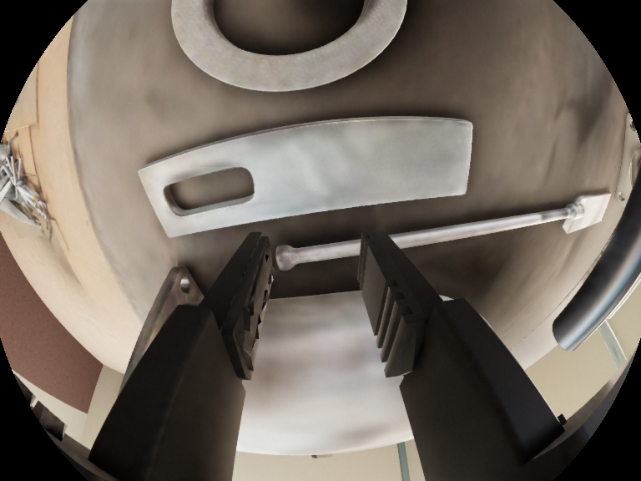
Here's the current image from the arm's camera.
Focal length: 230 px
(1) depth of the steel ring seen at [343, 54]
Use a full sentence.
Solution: The z-distance from the camera to the steel ring seen at [343, 54] is 6.2 centimetres.
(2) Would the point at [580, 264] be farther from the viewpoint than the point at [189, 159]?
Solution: Yes.
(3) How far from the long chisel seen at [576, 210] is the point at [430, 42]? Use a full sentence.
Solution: The real-world distance between the point at [430, 42] and the long chisel seen at [576, 210] is approximately 17.4 centimetres.
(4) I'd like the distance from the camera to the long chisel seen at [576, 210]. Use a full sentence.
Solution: From where the picture was taken, the long chisel seen at [576, 210] is about 10.1 centimetres away.
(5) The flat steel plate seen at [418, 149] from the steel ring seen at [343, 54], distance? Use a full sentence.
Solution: The distance of the flat steel plate seen at [418, 149] from the steel ring seen at [343, 54] is about 5.0 centimetres.
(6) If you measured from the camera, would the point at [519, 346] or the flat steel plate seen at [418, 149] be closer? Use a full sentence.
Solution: Of the point at [519, 346] and the flat steel plate seen at [418, 149], the lower depth value goes to the flat steel plate seen at [418, 149].
